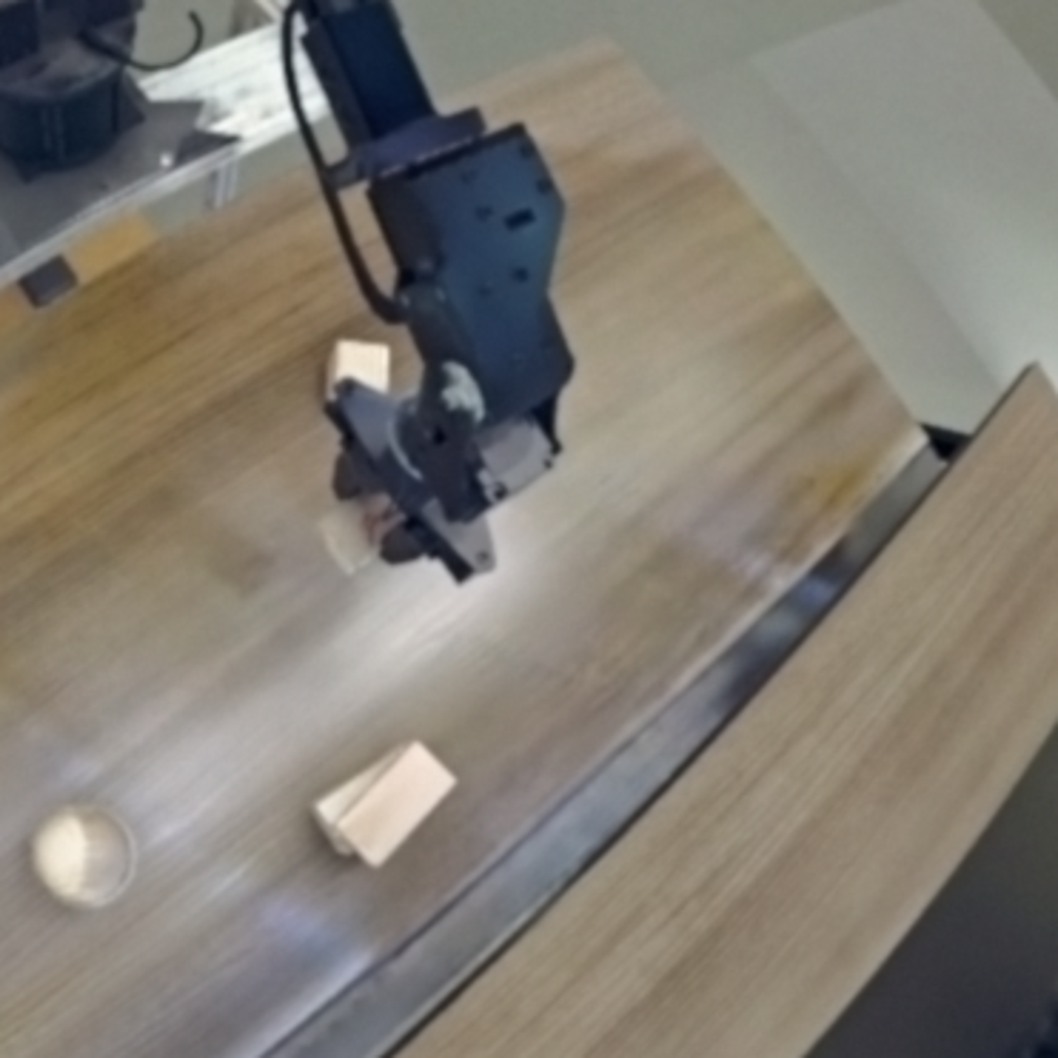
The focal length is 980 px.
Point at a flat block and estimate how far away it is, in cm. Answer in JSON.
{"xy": [426, 779], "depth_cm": 47.9}
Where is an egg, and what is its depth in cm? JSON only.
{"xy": [86, 859], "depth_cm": 39.5}
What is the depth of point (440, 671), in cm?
53.7
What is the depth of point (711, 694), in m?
0.578
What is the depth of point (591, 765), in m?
0.554
